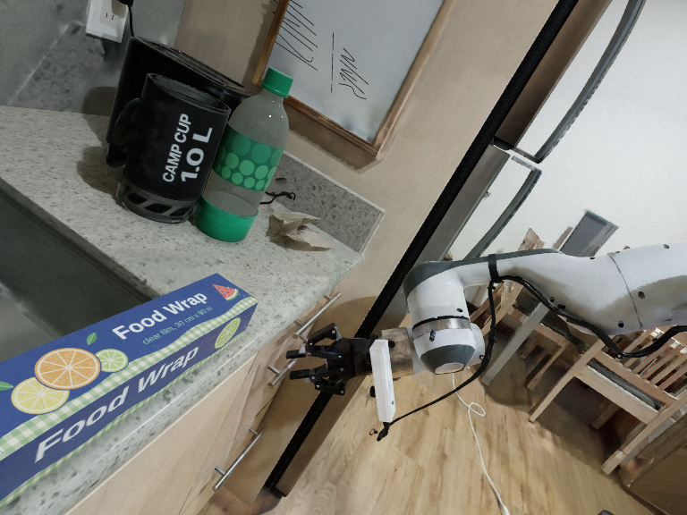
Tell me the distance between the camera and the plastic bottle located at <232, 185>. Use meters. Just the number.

0.550

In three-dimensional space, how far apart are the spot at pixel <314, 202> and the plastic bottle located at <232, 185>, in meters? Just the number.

0.288

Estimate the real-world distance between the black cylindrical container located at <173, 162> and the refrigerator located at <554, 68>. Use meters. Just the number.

0.639

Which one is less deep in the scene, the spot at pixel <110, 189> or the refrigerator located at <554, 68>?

spot at pixel <110, 189>

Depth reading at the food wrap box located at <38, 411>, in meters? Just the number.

0.226

